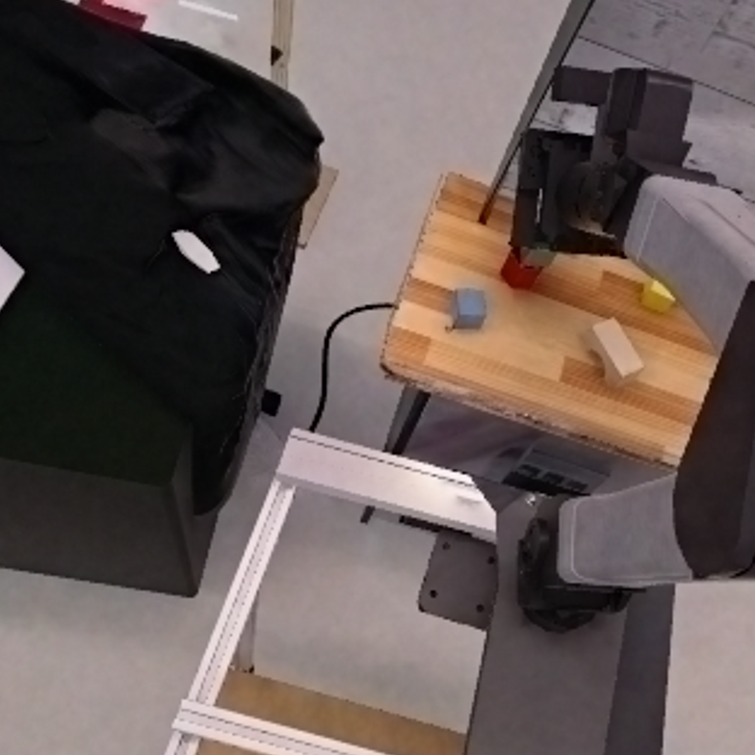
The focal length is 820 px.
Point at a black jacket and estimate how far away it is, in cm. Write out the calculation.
Location: (180, 165)
Opposite edges: (26, 275), (277, 87)
Apparent size = √((277 − 26)² + (275 − 87)²) = 314 px
True size ≈ 32.5 cm
Distance from the camera = focal length × true size / apparent size = 820 × 32.5 / 314 = 84.9 cm
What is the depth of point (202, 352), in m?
0.72
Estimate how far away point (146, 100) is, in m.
0.81
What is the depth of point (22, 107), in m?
0.79
